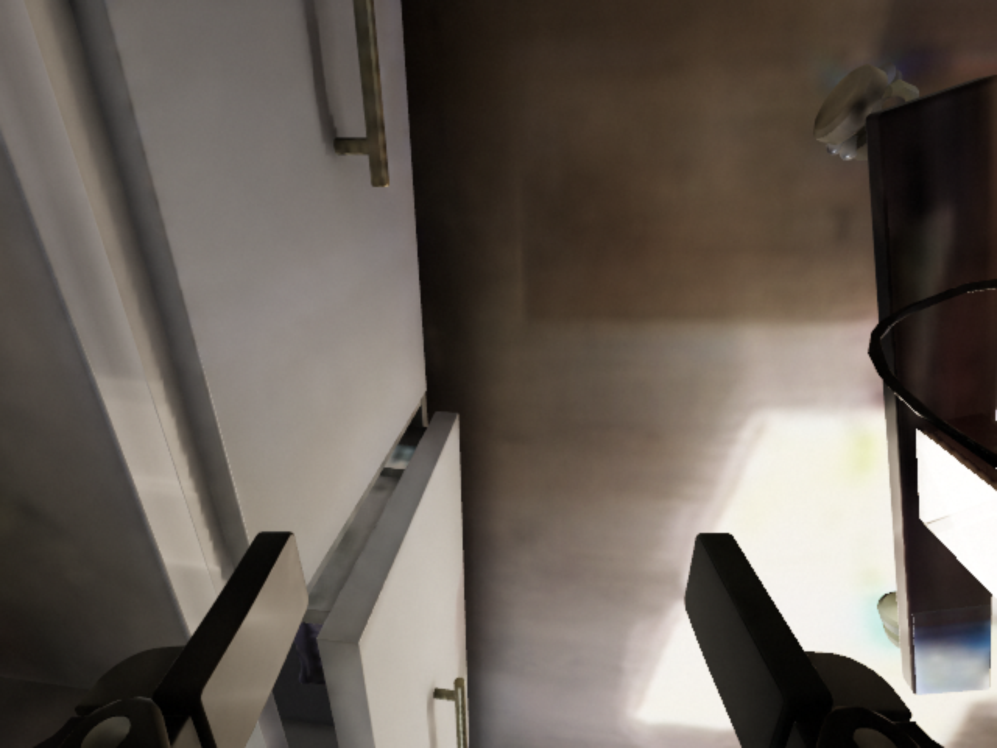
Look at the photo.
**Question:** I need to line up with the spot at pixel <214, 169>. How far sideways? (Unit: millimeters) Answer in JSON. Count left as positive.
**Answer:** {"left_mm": 98}

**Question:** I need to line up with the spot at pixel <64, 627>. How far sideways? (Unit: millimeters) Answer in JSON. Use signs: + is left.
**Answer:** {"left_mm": 166}

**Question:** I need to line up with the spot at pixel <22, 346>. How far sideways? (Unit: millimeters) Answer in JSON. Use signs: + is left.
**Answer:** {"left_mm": 132}

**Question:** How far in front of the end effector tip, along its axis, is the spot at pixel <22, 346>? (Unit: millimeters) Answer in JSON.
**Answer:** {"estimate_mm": 32}

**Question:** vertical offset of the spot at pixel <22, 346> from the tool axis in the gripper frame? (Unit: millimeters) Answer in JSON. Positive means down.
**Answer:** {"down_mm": -36}

